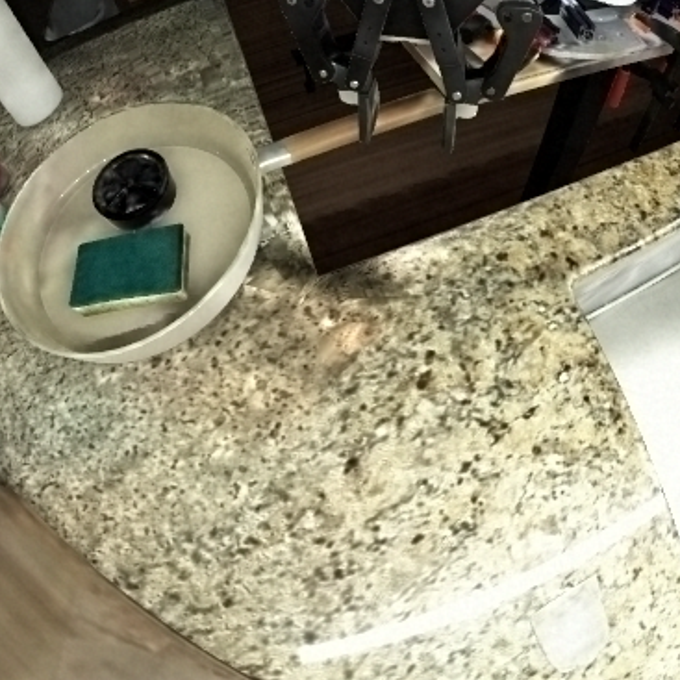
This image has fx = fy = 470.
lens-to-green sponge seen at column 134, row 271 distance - 392 mm.
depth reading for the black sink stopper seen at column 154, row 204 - 412 mm.
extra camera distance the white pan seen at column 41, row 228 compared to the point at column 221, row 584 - 116 mm.
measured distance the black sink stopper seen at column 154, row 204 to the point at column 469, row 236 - 297 mm.
